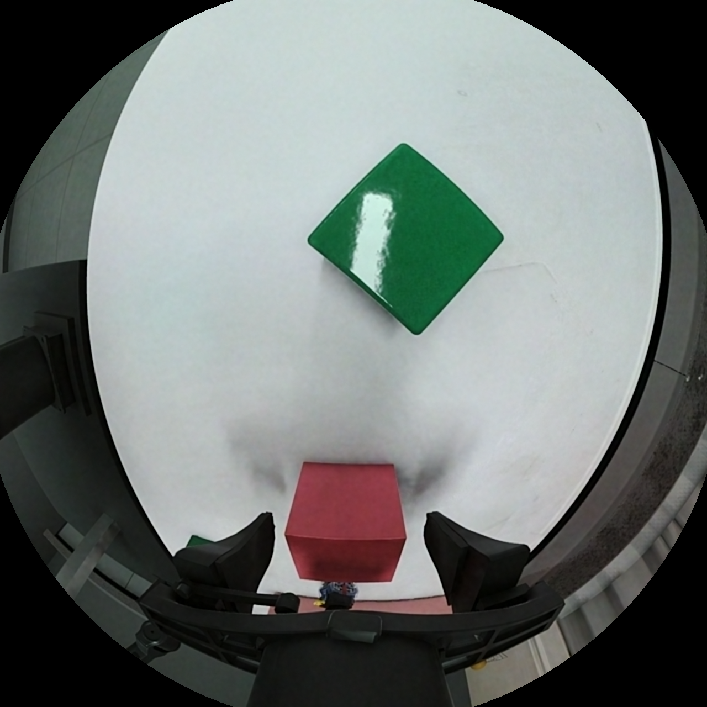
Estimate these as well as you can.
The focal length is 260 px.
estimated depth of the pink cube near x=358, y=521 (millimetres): 112
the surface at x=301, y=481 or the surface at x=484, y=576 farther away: surface at x=301, y=481
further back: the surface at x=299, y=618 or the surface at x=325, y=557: surface at x=325, y=557
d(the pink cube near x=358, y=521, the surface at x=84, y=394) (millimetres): 272
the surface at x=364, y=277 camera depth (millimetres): 76
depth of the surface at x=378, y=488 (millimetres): 135
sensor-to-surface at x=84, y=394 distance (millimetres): 150
